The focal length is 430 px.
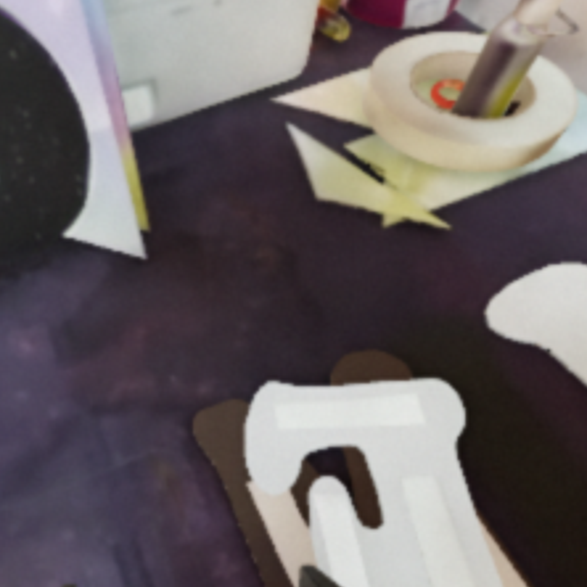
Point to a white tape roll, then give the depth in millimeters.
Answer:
(416, 120), 360 millimeters

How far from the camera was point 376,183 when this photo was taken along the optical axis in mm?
342

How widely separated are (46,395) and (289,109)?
29.3 cm

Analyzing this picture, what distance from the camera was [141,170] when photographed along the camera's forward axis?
1.055ft

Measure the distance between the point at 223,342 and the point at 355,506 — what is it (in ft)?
0.361

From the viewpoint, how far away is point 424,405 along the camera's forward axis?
0.240m

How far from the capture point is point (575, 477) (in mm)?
237

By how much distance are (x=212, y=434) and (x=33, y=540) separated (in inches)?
3.99

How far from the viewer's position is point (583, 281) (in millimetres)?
318

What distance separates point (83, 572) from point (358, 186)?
29.4 cm

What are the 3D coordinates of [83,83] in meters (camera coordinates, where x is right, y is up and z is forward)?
(-0.114, 0.103, 0.227)

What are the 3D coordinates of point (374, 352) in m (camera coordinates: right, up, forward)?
(0.037, -0.039, 0.257)

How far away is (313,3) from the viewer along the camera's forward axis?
378 mm

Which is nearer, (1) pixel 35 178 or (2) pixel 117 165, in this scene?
(1) pixel 35 178

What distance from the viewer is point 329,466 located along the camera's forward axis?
21.1cm

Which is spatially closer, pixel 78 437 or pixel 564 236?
pixel 78 437

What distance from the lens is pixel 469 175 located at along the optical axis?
36.5 centimetres
